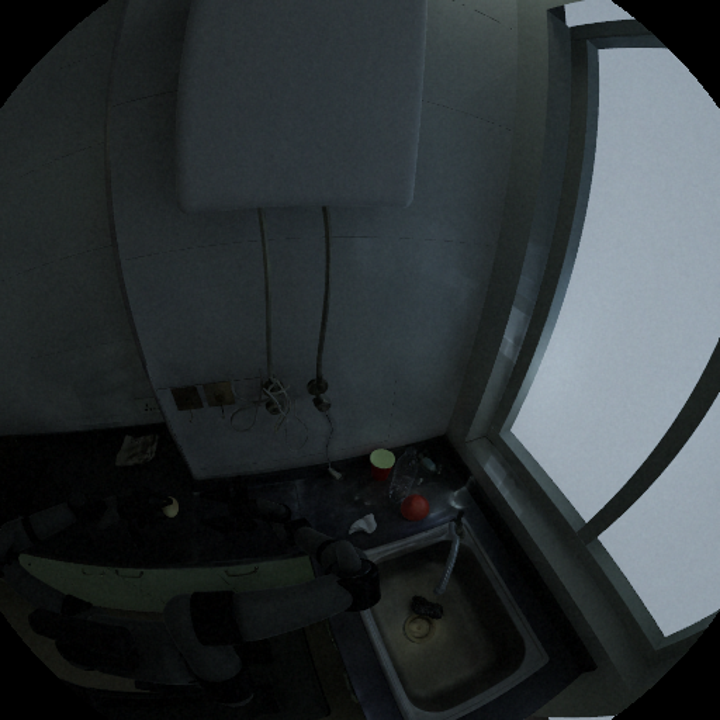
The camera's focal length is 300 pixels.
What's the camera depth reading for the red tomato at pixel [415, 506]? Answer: 0.752 meters
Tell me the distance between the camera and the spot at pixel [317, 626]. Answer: 0.999 meters
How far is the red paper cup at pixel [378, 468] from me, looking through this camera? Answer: 0.850 meters
